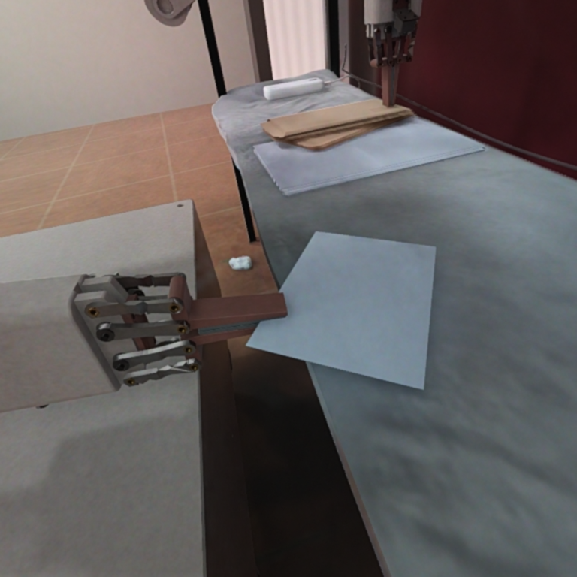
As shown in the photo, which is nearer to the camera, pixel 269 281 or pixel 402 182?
pixel 402 182

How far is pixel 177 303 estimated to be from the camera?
210 mm

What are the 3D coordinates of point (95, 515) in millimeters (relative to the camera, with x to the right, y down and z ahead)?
(-120, 140, 218)

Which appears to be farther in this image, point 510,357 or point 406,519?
point 510,357

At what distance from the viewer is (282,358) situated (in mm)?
818

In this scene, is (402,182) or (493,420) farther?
(402,182)

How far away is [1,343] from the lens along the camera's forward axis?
0.662 feet

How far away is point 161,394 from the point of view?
28.4 centimetres

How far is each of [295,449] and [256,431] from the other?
8.6 centimetres

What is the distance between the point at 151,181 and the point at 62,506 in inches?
73.61

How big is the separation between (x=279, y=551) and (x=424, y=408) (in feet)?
1.535

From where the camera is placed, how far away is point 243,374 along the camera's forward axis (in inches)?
31.34

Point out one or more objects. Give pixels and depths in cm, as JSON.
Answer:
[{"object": "brown envelope", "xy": [327, 114], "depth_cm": 64.2}, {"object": "tan envelope", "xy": [326, 137], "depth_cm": 58.6}, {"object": "white power bank", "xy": [269, 95], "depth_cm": 89.1}, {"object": "large paper sheet", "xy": [303, 163], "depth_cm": 53.1}]

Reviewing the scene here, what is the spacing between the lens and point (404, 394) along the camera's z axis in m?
0.215

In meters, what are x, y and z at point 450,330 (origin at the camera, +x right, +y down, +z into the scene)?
(0.115, 0.030, 0.250)

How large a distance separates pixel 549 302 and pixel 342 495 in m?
0.470

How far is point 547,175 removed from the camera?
1.376 ft

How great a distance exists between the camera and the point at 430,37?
0.894 m
